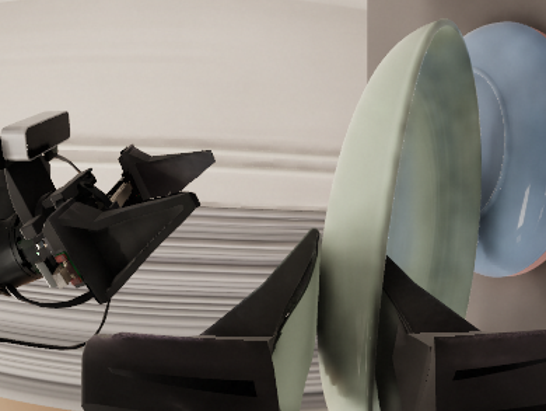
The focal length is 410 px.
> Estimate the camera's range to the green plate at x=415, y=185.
The green plate at x=415, y=185 is at a depth of 0.186 meters.
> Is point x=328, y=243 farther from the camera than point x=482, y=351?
yes
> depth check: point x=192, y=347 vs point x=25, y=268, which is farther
Between point x=25, y=268 and point x=192, y=347, the one that lies farther from the camera is point x=25, y=268.
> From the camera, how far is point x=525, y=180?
By my estimate, point x=525, y=180 is 0.203 meters from the camera.
